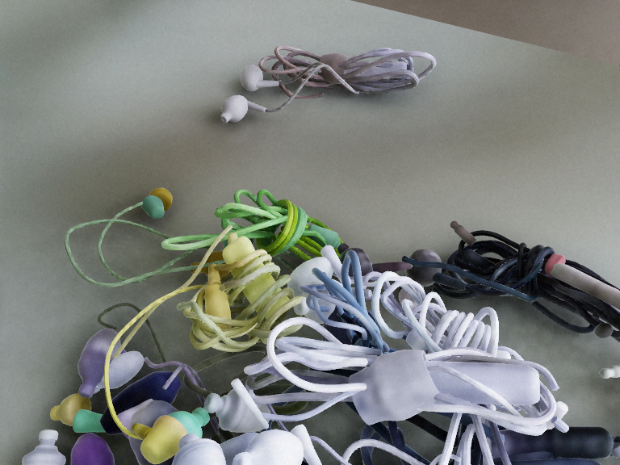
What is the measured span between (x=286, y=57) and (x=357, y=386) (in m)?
0.20

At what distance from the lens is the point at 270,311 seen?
0.575ft

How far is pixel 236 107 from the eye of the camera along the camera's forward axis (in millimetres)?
284

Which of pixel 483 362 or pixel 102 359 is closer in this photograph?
pixel 483 362

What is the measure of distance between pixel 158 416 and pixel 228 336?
1.10 inches

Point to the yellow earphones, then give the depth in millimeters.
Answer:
[152, 447], 145 millimeters

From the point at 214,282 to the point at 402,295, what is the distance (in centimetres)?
6.0

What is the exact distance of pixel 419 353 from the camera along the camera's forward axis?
0.15 metres

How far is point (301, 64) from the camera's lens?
0.31 meters

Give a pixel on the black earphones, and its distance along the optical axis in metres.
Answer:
(542, 279), 0.204 metres

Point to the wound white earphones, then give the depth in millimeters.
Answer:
(416,301), 190 millimeters

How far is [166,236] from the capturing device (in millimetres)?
230

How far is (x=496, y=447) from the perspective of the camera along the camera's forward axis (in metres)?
0.16

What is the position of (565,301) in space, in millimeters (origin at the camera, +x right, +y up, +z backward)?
(84, -23, -198)

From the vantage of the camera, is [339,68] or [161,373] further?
[339,68]

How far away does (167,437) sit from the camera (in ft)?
0.48

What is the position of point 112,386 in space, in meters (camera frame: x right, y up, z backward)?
(-0.060, -0.047, -0.183)

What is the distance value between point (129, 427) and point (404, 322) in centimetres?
8.4

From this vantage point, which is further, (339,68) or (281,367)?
(339,68)

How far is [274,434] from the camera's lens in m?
0.14

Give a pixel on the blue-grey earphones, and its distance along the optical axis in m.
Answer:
(344, 319), 0.175 m
